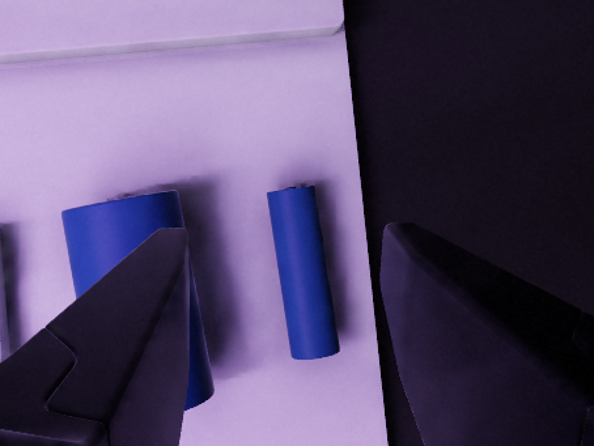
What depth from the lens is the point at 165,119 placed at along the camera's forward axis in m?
0.236

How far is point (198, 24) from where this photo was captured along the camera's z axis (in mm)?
223

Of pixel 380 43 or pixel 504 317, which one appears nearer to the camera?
pixel 504 317

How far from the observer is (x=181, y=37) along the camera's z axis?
22.3 cm

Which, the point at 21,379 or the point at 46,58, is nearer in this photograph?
the point at 21,379

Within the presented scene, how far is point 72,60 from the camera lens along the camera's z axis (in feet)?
0.762

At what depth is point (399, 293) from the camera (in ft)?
0.341

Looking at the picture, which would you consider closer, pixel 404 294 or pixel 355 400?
pixel 404 294

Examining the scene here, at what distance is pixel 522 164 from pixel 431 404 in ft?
0.572

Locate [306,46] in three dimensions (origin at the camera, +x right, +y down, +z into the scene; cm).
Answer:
(0.3, -5.5, 24.1)

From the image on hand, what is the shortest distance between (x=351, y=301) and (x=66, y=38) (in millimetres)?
115

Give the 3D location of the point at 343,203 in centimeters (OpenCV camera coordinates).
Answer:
(1.4, -0.6, 24.3)

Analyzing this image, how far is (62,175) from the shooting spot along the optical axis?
0.233 m

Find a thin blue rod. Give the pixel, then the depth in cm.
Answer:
[312,275], 22.8 cm

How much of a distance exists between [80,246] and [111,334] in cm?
13.8

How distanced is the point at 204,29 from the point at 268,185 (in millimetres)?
51

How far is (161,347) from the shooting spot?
0.082 m

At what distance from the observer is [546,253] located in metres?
0.257
